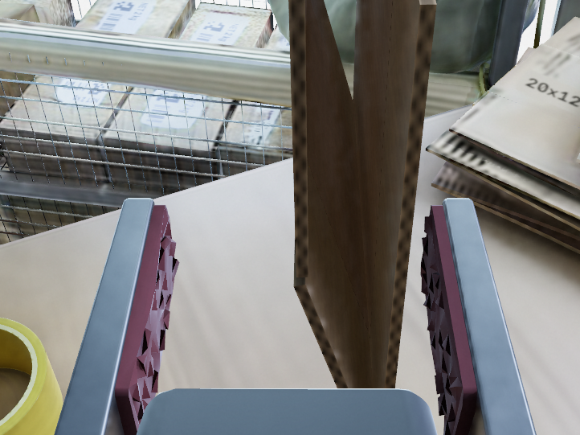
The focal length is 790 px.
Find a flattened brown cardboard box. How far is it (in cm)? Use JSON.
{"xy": [365, 135], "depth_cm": 28.9}
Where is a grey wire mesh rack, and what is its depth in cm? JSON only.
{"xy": [264, 77], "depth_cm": 97.2}
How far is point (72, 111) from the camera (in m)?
1.185
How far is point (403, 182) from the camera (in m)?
0.163
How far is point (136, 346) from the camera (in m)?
0.117
